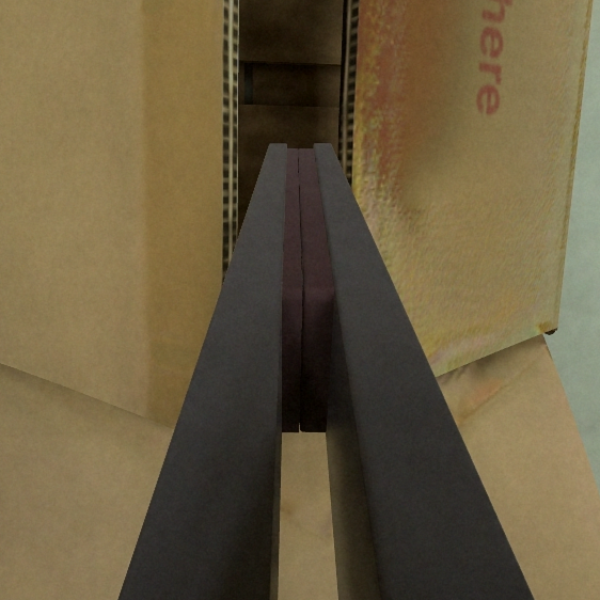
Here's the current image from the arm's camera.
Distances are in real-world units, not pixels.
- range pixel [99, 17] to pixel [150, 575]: 17 centimeters
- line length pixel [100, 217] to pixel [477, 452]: 20 centimeters
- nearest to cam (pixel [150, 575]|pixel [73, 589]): pixel [150, 575]
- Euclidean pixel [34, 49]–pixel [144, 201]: 7 centimeters
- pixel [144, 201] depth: 15 centimeters
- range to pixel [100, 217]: 16 centimeters
